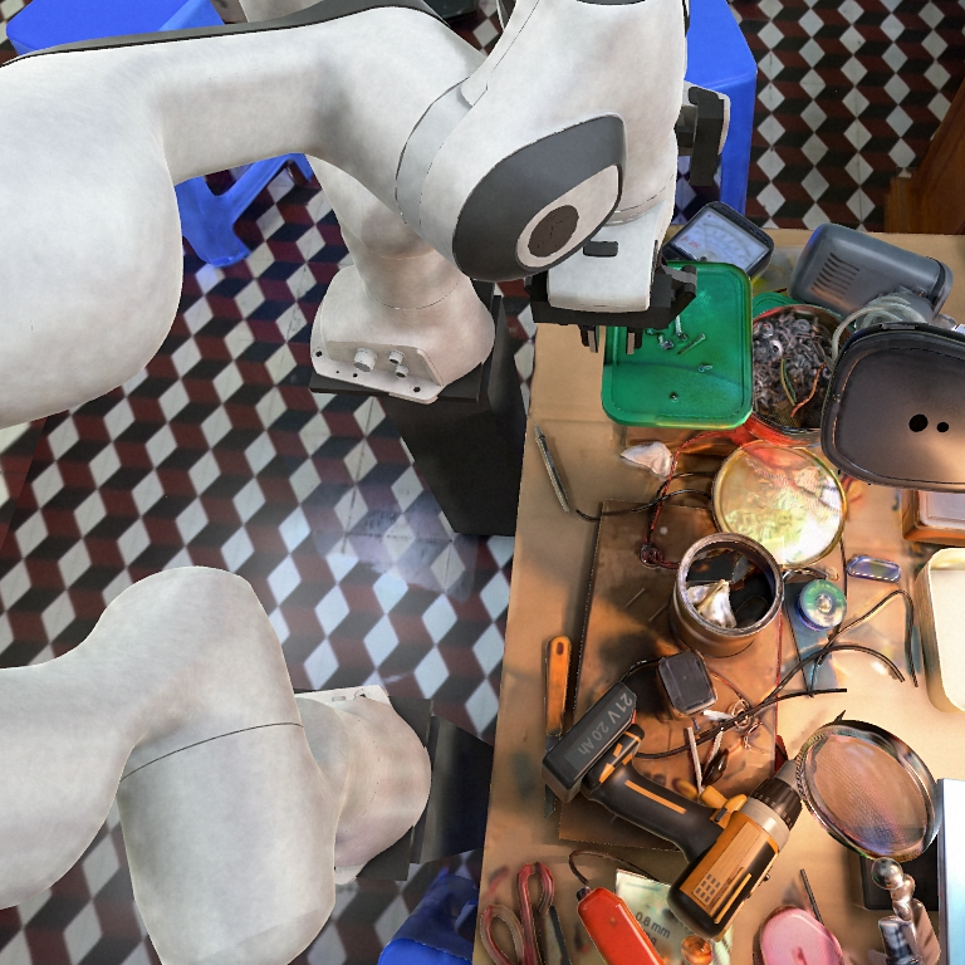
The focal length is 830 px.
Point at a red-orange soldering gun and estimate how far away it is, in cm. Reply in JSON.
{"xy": [621, 929], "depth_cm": 69.7}
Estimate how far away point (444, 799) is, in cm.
90.6
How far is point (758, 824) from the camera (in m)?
0.725
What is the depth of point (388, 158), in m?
0.417
